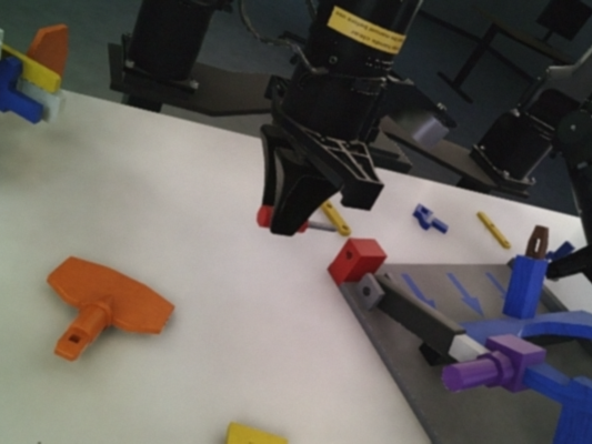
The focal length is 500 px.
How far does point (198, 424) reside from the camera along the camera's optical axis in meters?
0.286

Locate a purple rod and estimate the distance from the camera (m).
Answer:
[452, 373], 0.318 m

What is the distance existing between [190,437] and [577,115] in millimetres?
566

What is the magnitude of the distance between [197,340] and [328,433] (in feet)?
0.340

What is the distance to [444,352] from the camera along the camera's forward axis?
366mm

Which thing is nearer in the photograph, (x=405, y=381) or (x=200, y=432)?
(x=200, y=432)

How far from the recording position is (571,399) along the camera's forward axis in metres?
0.315

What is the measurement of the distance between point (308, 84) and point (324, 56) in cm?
2.0

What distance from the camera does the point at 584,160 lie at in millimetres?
585

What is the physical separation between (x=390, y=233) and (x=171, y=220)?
0.845 ft

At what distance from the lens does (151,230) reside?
1.286 ft

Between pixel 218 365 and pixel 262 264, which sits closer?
pixel 218 365

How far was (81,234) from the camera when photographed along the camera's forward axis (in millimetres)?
356

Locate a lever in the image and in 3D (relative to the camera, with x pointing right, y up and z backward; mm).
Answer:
(420,211), at (153, 13, -621)

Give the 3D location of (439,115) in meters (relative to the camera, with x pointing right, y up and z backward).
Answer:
(0.097, 0.072, -0.342)

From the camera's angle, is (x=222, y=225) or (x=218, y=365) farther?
(x=222, y=225)

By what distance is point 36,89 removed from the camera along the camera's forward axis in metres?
0.357

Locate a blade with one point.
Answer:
(139, 313)

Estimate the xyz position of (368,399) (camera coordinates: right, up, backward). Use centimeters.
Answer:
(5.2, -12.7, -36.0)

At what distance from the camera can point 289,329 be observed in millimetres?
378

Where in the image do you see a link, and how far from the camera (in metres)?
[495, 232], 0.686 metres
